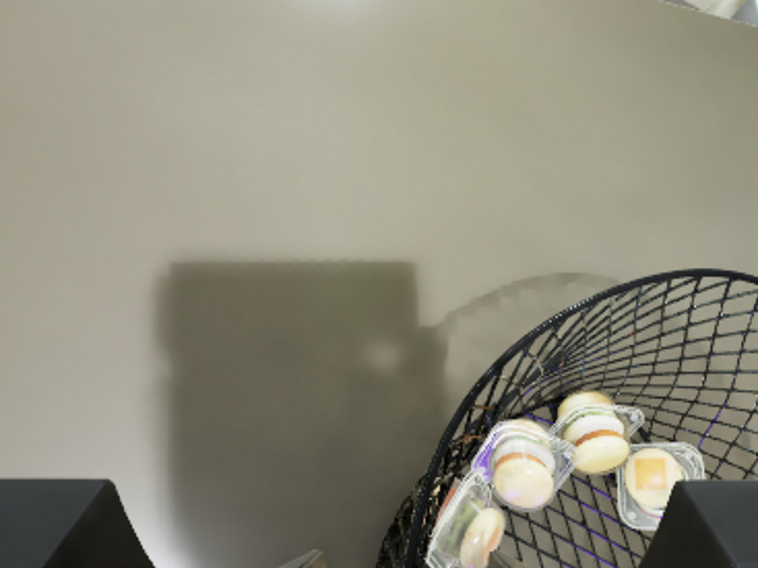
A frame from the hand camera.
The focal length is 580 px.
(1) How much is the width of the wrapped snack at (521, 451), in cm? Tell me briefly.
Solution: Somewhere near 3.2 cm.
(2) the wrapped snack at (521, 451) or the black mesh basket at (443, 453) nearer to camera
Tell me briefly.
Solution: Looks like the black mesh basket.
